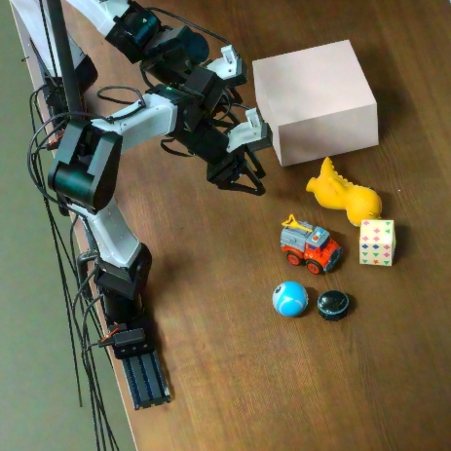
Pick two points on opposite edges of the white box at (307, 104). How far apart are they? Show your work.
Actual size ≈ 21.3 cm
Opposite edges: (262, 115), (370, 90)
Size in the image = √((370 - 262)² + (115 - 90)²) = 111 px
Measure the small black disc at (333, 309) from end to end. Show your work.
Actual size ≈ 5.4 cm
Opposite edges: (333, 290), (333, 321)
Size in the image = 321 - 290 = 31 px
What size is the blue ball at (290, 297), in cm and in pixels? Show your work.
Actual size ≈ 5.9 cm
Opposite edges: (290, 281), (290, 316)
Size in the image = 316 - 281 = 35 px
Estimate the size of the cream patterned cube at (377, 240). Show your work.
Actual size ≈ 7.8 cm
Opposite edges: (377, 220), (377, 264)
Size in the image = 264 - 220 = 44 px
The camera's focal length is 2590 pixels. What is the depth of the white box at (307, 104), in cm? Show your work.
Depth = focal length × actual size / size in the image = 2590 × 21.3 / 111 = 497.0 cm
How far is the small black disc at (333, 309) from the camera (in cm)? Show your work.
Depth = focal length × actual size / size in the image = 2590 × 5.4 / 31 = 451.2 cm
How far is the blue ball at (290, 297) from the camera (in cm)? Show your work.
Depth = focal length × actual size / size in the image = 2590 × 5.9 / 35 = 436.6 cm
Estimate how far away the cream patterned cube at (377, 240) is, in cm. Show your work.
Depth = focal length × actual size / size in the image = 2590 × 7.8 / 44 = 459.1 cm
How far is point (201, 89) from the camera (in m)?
4.359
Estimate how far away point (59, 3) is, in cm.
424.5
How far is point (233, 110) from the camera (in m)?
4.821
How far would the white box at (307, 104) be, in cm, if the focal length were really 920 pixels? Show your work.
Depth = focal length × actual size / size in the image = 920 × 21.3 / 111 = 176.5 cm
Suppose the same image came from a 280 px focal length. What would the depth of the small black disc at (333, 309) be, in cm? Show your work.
Depth = focal length × actual size / size in the image = 280 × 5.4 / 31 = 48.8 cm
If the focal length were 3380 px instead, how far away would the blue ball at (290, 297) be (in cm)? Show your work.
Depth = focal length × actual size / size in the image = 3380 × 5.9 / 35 = 569.8 cm
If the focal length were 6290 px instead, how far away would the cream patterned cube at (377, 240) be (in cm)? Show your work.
Depth = focal length × actual size / size in the image = 6290 × 7.8 / 44 = 1115.0 cm
